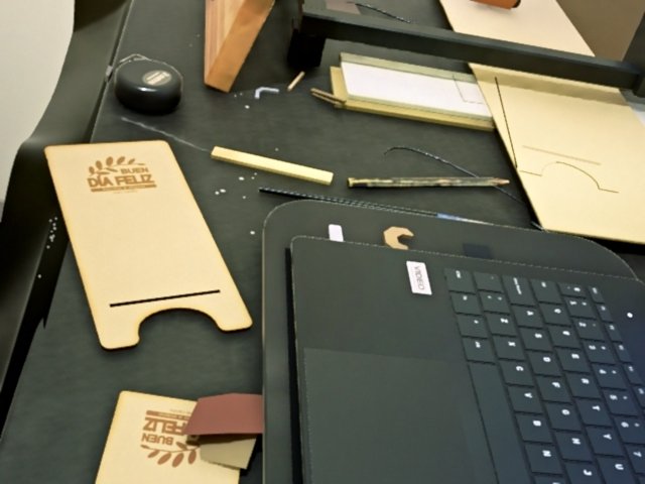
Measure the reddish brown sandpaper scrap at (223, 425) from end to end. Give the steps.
Real size ≈ 3.3 cm
Opposite edges: (189, 418), (257, 433)
Size in pixels = √((257 - 189)² + (433 - 418)²) = 70 px
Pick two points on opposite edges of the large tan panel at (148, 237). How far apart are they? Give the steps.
Real size ≈ 8.6 cm
Opposite edges: (75, 259), (205, 221)
Size in pixels = √((205 - 75)² + (259 - 221)²) = 135 px
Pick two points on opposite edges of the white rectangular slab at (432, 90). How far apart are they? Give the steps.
Real size ≈ 12.9 cm
Opposite edges: (341, 75), (484, 99)
Size in pixels = √((484 - 341)² + (99 - 75)²) = 145 px
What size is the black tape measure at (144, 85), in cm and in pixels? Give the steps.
Real size ≈ 5.1 cm
Opposite edges: (114, 75), (181, 97)
Size in pixels = √((181 - 114)² + (97 - 75)²) = 71 px
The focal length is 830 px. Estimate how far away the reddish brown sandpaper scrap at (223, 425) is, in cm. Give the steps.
Distance from the camera = focal length · real size / size in pixels = 830 · 3.3 / 70 = 39.1 cm
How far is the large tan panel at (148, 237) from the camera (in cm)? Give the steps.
Distance from the camera = focal length · real size / size in pixels = 830 · 8.6 / 135 = 52.9 cm
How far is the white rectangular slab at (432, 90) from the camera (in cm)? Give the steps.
Distance from the camera = focal length · real size / size in pixels = 830 · 12.9 / 145 = 73.8 cm
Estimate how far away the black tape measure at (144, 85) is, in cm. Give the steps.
Distance from the camera = focal length · real size / size in pixels = 830 · 5.1 / 71 = 59.6 cm
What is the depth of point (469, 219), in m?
0.599
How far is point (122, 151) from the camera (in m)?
0.567
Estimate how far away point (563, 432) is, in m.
0.419
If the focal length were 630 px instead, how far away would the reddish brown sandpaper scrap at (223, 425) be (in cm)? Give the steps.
Distance from the camera = focal length · real size / size in pixels = 630 · 3.3 / 70 = 29.7 cm
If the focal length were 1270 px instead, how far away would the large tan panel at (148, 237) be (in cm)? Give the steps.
Distance from the camera = focal length · real size / size in pixels = 1270 · 8.6 / 135 = 80.9 cm
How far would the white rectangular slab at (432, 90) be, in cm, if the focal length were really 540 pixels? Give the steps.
Distance from the camera = focal length · real size / size in pixels = 540 · 12.9 / 145 = 48.0 cm
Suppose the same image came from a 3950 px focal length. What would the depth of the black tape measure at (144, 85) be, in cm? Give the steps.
Distance from the camera = focal length · real size / size in pixels = 3950 · 5.1 / 71 = 283.7 cm
